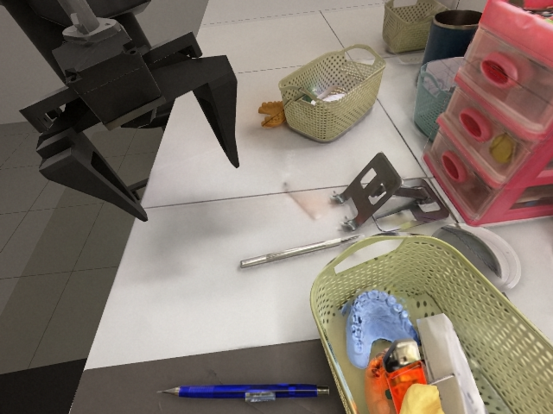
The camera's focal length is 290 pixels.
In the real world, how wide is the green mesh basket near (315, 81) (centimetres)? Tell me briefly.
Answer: Approximately 18.7 cm.
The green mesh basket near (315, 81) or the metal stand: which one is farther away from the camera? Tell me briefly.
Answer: the green mesh basket
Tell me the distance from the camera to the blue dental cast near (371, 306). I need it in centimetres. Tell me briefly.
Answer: The depth is 25.5 cm.
